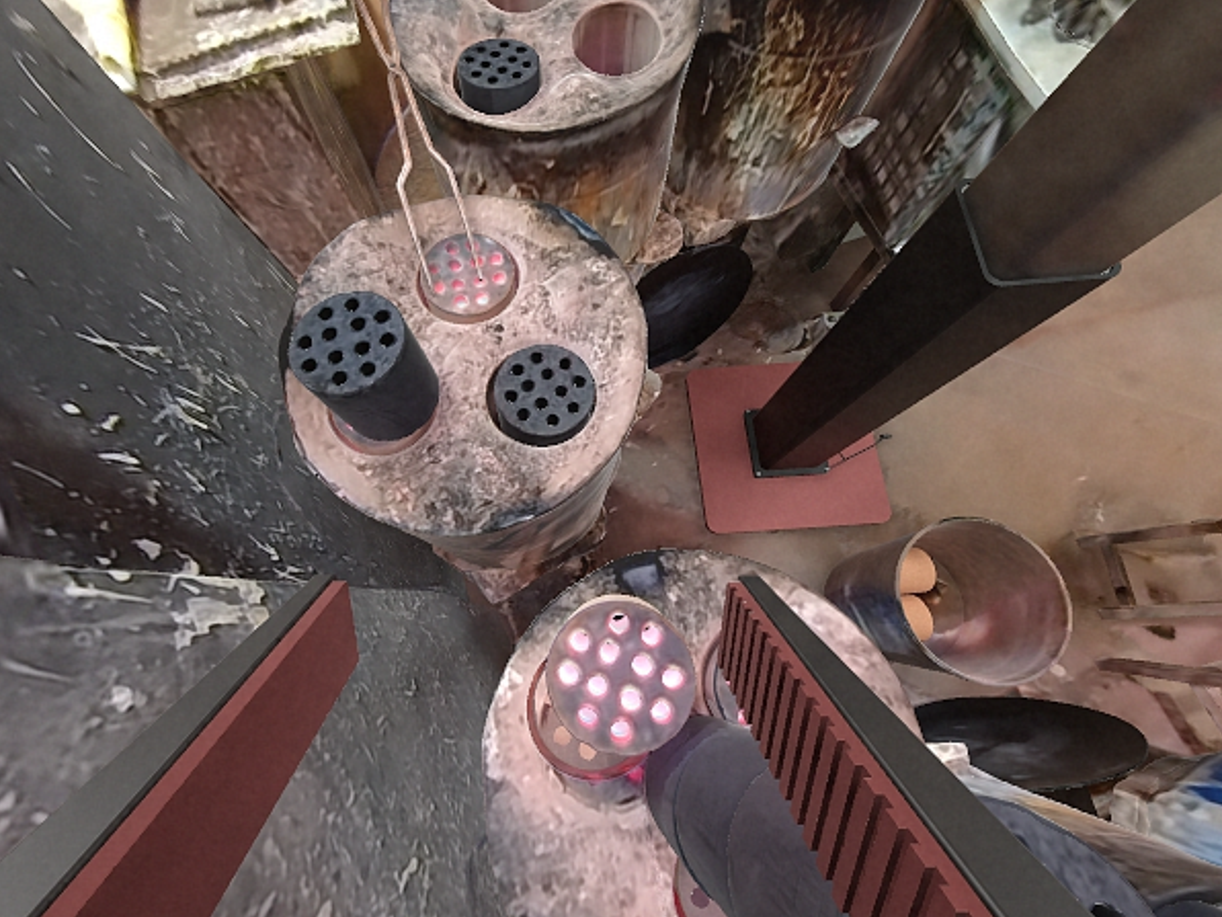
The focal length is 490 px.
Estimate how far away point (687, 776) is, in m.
0.297
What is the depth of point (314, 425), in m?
0.486
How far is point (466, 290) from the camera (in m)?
0.516
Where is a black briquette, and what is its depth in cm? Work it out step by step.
Pixel: (363, 355)
Endpoints: (328, 406), (407, 326)
Apparent size = √((407 − 328)² + (406 − 326)²) = 112 px
Real size ≈ 9.3 cm
Depth = focal length × real size / apparent size = 490 × 9.3 / 112 = 40.7 cm
